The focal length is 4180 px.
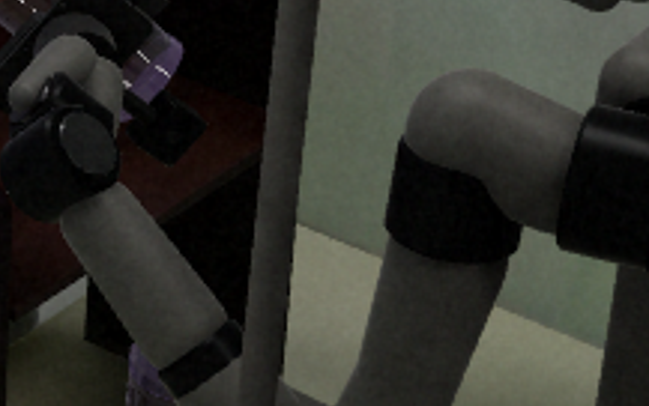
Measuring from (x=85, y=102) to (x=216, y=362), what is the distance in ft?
0.665

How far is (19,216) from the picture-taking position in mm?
3060

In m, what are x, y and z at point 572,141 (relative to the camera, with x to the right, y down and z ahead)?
(0.155, -0.038, 2.616)

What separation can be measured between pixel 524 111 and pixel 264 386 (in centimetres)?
34.9

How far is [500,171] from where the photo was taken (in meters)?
2.615

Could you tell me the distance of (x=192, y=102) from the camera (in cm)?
323.6

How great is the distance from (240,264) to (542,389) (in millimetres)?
299

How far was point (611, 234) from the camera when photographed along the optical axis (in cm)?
260.6

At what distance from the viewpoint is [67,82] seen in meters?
2.798

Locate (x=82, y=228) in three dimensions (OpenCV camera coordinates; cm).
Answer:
(-15.9, 1.7, 274.2)

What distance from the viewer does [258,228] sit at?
2.308 metres

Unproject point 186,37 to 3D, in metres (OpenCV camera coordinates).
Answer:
(-0.107, -0.129, 3.257)

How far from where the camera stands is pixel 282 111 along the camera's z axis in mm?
2266

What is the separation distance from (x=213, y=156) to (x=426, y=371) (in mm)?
525

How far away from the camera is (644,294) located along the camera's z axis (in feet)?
9.042

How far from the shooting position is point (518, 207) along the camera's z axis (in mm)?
2626

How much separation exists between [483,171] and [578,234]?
71 millimetres
